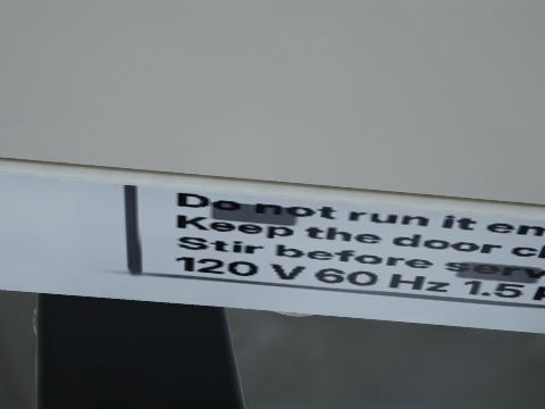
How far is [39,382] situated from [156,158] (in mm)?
83

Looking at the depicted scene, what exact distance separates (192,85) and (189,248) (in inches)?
0.95

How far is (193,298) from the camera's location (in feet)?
0.64

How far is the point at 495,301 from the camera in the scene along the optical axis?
190mm

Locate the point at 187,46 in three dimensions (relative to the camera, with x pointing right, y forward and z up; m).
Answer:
(-0.008, 0.166, 0.015)

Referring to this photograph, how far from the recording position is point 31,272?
0.627 ft

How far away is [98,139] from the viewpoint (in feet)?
0.53

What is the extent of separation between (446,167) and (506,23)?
0.02m

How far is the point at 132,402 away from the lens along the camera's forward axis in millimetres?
230

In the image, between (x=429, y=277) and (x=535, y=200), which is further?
(x=429, y=277)

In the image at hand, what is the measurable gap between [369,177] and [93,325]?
0.319ft

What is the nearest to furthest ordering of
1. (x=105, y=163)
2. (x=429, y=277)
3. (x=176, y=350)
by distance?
(x=105, y=163) < (x=429, y=277) < (x=176, y=350)

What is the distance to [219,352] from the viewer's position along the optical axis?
0.801ft

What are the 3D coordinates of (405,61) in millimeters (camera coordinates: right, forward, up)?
(12, 167, 13)

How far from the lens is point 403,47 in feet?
0.55

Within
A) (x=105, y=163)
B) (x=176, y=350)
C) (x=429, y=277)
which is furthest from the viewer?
(x=176, y=350)

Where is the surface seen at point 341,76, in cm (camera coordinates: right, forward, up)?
(0.6, 16.6, 1.2)

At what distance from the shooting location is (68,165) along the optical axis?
160 millimetres

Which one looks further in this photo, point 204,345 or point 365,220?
point 204,345

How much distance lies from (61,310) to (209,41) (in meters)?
0.10

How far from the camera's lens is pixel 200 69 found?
0.541 feet

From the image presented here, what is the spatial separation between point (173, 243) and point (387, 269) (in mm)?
22

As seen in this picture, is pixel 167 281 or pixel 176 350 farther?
pixel 176 350
